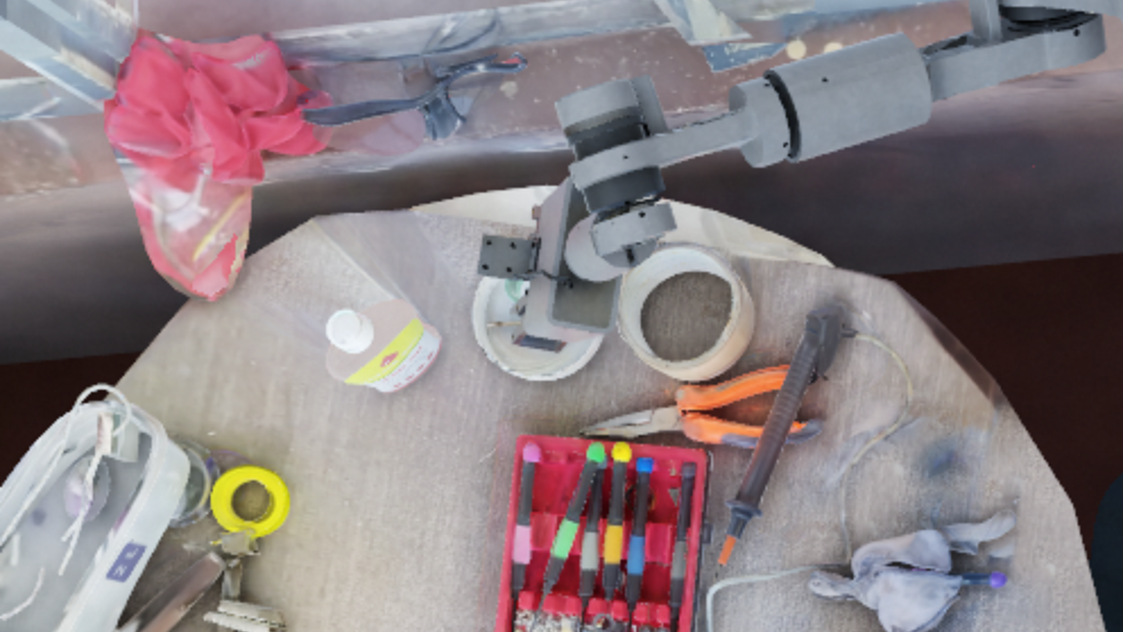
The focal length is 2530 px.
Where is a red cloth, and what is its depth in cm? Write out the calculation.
Position in the image: (220, 118)
Edges: (140, 225), (262, 40)
Apparent size = √((262 − 140)² + (225 − 40)²) = 222 px
Real size ≈ 15.9 cm
Distance from the camera = focal length × real size / apparent size = 2530 × 15.9 / 222 = 181.2 cm
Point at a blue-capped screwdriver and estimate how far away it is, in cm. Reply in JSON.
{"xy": [644, 490], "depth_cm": 176.6}
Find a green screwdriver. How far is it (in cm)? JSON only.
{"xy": [558, 544], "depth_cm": 175.7}
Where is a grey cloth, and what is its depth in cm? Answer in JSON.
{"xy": [911, 601], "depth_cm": 171.8}
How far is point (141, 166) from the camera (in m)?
1.81
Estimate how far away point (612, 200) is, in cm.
143.4
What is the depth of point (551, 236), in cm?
160.1
